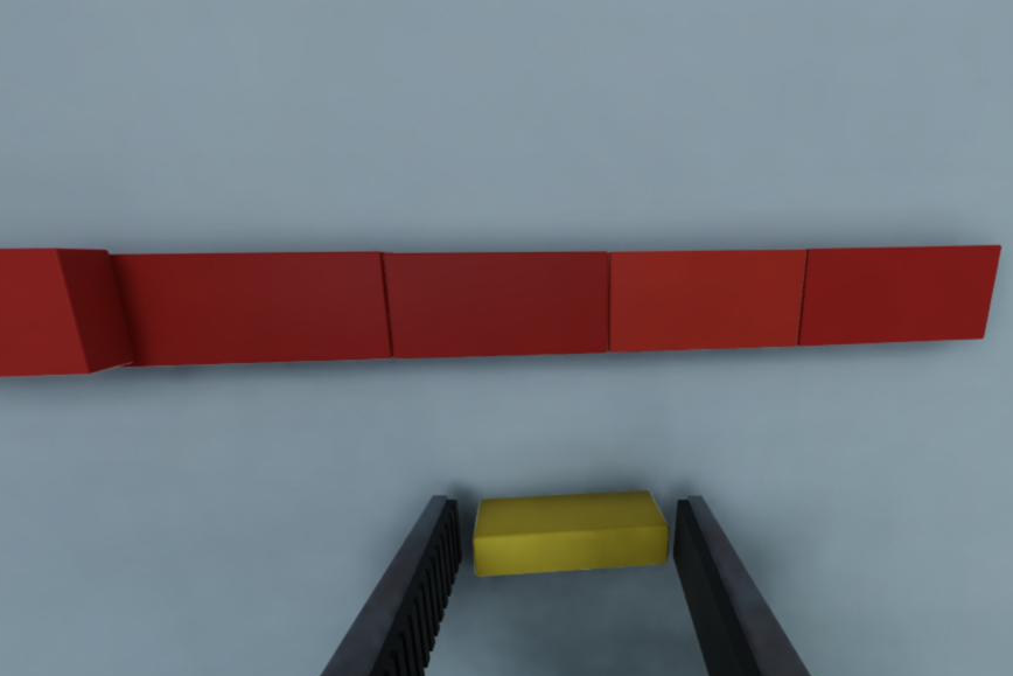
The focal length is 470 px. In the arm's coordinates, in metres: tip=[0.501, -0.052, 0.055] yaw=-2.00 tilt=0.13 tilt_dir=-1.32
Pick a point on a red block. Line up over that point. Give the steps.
Red block: at (715, 286)
Spot straight below the gripper: (565, 498)
Error right in the picture ≈ 0.040 m
Error up in the picture ≈ 0.069 m
Picture right, in the arm's axes = (cos(yaw), sin(yaw)) = (cos(-2.00), sin(-2.00)) = (-0.416, -0.909)
Picture up, in the arm's axes = (-sin(yaw), cos(yaw)) = (0.909, -0.416)
Move = error right × picture right + error up × picture up = 0.040 × (-0.416, -0.909) + 0.069 × (0.909, -0.416) = (0.046, -0.065) m
New position = tip + move = (0.501, -0.052) + (0.046, -0.065) = (0.547, -0.117) m
Length of the move = √(0.046² + (-0.065)²) = 0.080 m
Already lined up (within 0.02 m)? 0.080 ≥ 0.02, so no
